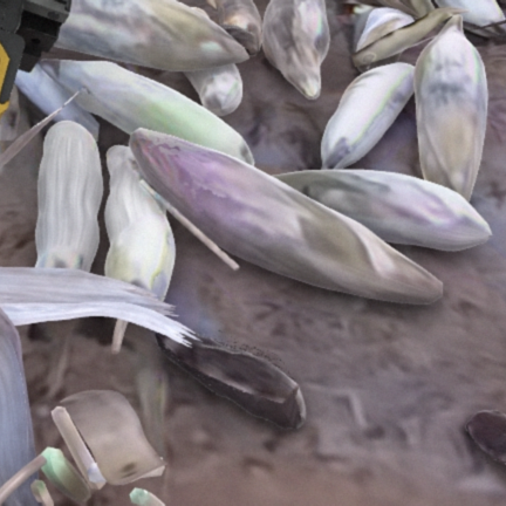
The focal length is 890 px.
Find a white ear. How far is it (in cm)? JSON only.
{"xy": [65, 220], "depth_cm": 63.2}
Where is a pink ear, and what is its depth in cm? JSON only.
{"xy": [202, 195], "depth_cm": 62.5}
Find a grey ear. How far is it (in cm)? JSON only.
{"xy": [457, 62], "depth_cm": 76.2}
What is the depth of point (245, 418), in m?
0.553
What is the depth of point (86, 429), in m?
0.265
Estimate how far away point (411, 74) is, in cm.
80.7
